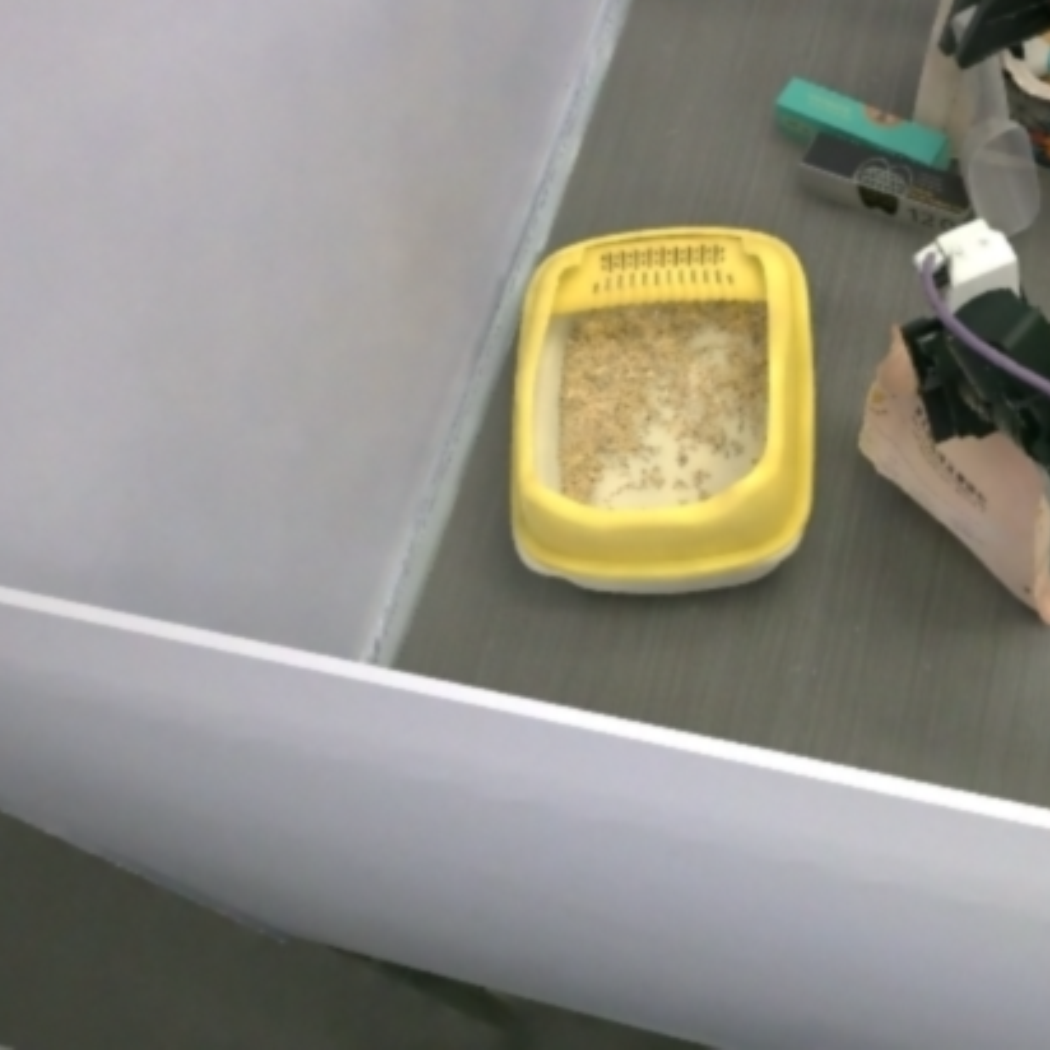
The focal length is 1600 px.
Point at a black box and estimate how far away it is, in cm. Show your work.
Location: (857, 164)
Edge pixels: (879, 214), (899, 155)
Size in the image = √((899 − 879)² + (214 − 155)²) = 62 px
True size ≈ 6.4 cm
Depth = focal length × true size / size in the image = 1600 × 6.4 / 62 = 165.2 cm
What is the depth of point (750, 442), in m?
1.562
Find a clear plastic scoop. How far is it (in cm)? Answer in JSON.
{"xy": [1000, 179], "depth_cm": 133.1}
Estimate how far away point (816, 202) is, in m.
1.686
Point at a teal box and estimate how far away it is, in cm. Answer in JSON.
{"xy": [806, 100], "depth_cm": 168.8}
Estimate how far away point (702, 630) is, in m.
1.483
